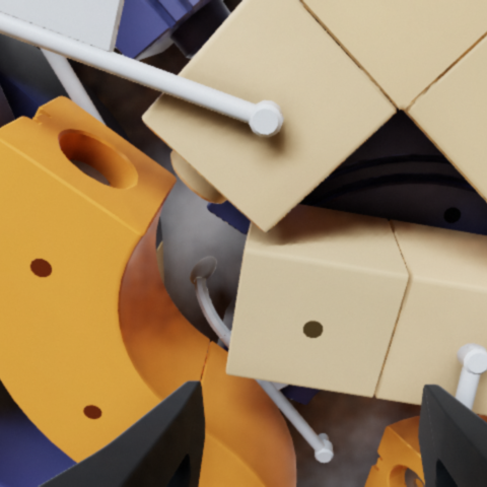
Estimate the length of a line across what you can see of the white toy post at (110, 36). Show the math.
Actual span ≈ 1.2 cm
Endpoints: (98, 68), (123, 3)
Span in the image = √((123 − 98)² + (68 − 3)²) = 70 px
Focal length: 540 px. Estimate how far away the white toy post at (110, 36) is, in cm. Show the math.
Depth = focal length × actual span / span in the image = 540 × 1.2 / 70 = 9.3 cm
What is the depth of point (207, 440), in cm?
13.2
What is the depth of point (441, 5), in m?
0.09
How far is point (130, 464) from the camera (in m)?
0.07
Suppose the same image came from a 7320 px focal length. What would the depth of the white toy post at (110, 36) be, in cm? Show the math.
Depth = focal length × actual span / span in the image = 7320 × 1.2 / 70 = 125.5 cm
